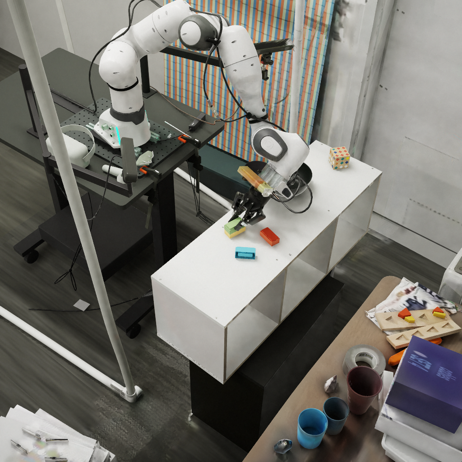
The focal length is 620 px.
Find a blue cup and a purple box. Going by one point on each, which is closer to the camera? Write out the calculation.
Blue cup: at (307, 425), depth: about 164.6 cm
Purple box: at (418, 395), depth: about 146.9 cm
Depths: 146.9 < 164.6
Closer to the camera: purple box
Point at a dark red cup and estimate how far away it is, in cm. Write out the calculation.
Position in the image: (363, 387)
Opposite edges: (363, 365), (366, 411)
Apparent span = sqrt((366 - 363)^2 + (411 - 365)^2) = 46 px
Physical span: about 12.9 cm
Distance = focal length * physical span / apparent span = 620 * 12.9 / 46 = 173.9 cm
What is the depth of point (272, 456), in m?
1.596
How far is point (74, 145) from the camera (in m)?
2.192
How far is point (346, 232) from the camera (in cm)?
249.2
